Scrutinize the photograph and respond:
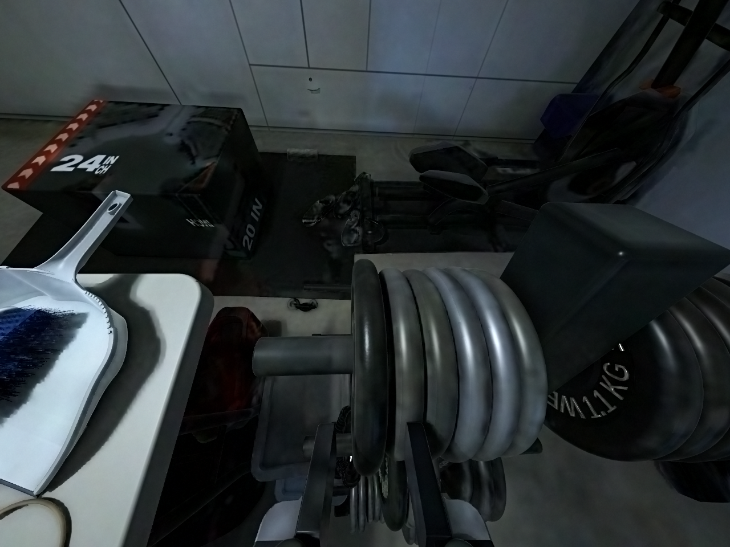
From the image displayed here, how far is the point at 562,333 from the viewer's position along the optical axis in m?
0.115

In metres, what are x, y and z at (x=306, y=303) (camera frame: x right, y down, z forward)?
(-0.316, 0.165, 1.230)

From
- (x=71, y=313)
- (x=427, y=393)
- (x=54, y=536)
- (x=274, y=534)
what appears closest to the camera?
(x=274, y=534)

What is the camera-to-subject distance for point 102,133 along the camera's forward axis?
3.427ft

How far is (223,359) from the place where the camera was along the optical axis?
2.800 feet

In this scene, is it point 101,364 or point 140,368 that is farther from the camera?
point 140,368

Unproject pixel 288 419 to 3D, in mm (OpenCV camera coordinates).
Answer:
(-231, 443, 690)

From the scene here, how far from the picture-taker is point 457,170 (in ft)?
4.270

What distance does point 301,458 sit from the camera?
25.59 inches

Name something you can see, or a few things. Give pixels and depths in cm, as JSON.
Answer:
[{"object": "weight rack", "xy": [605, 256], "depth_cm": 9.1}, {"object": "jumping box", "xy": [202, 183], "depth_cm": 93.0}, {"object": "barbell plate", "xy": [372, 329], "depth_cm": 10.3}]

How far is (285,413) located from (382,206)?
1335 millimetres

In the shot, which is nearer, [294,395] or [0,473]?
[0,473]

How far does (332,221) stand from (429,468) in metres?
1.509

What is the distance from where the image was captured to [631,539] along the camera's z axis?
89.0 centimetres

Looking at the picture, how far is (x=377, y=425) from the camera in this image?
0.318ft

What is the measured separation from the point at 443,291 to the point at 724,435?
0.152 metres

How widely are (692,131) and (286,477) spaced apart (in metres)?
2.186

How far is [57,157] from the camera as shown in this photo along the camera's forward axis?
0.957 metres
